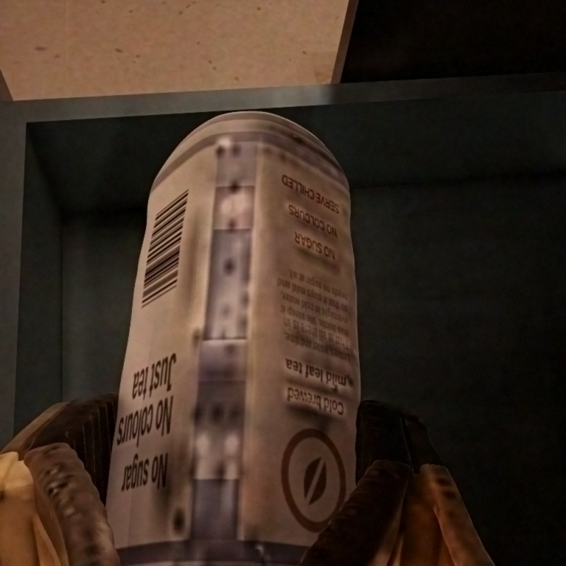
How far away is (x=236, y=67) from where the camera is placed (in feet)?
3.246

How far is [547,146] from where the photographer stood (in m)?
0.393

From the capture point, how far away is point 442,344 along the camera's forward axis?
1.129 feet

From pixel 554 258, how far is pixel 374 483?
32.2 cm

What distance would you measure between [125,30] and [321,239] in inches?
38.60

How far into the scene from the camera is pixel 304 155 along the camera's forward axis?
0.596 ft

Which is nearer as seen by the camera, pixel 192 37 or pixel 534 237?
pixel 534 237

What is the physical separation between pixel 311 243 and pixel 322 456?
0.061 meters

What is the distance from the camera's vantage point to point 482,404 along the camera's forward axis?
1.076 feet

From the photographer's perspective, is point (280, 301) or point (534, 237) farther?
point (534, 237)

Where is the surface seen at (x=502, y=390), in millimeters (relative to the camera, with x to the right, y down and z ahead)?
(127, 62, 333)

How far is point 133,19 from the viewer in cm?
102.4

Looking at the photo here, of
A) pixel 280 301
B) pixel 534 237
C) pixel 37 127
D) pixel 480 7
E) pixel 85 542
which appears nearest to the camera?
pixel 85 542

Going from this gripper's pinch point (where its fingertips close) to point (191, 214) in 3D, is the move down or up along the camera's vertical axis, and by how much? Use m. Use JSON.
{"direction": "up", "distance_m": 0.062}

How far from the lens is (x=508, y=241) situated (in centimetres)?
38.7

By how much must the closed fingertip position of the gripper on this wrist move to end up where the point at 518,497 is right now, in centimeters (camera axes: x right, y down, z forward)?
(13.6, 7.1, 13.0)

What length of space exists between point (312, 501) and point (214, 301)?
0.054 metres

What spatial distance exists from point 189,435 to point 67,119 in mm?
224

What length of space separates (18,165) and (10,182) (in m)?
0.011

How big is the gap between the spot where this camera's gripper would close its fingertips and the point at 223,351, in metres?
0.041

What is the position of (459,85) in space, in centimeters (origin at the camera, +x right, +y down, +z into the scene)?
(10.4, -11.6, 34.0)

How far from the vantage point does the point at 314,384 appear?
14.9 cm

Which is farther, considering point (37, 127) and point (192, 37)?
point (192, 37)

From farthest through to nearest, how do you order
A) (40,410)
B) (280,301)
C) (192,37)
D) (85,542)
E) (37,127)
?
1. (192,37)
2. (37,127)
3. (40,410)
4. (280,301)
5. (85,542)

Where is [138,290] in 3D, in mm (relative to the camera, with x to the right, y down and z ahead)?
(-44, 2, 176)

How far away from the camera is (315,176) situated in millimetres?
183

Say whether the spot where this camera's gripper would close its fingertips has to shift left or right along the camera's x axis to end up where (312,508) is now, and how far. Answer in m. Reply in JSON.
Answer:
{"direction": "right", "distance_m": 0.019}
